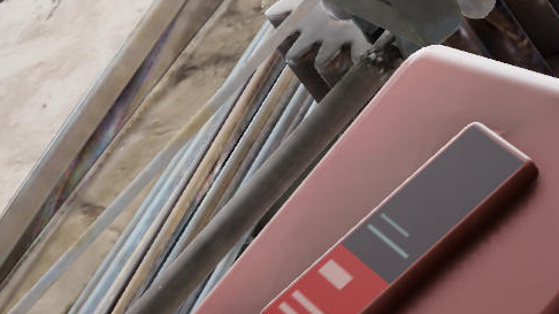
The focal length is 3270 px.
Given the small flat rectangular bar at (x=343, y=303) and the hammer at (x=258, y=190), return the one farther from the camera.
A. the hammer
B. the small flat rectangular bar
A.
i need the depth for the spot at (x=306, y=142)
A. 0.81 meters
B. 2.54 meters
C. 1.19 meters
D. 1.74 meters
B.
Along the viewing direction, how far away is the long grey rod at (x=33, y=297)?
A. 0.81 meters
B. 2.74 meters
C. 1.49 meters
B.
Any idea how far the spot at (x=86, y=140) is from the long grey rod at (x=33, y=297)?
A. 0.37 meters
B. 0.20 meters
A.
